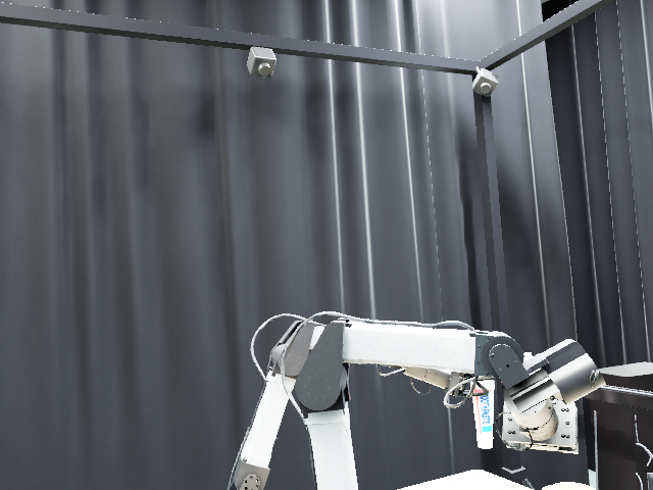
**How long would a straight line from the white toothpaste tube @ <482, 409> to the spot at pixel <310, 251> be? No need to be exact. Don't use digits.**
one hundred eleven centimetres

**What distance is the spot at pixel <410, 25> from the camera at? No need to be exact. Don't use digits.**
two hundred fifty-one centimetres

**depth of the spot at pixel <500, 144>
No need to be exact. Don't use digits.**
two hundred fifty-two centimetres

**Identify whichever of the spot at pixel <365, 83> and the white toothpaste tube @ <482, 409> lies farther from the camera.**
the spot at pixel <365, 83>

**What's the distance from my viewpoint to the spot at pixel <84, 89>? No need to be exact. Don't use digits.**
two hundred twelve centimetres

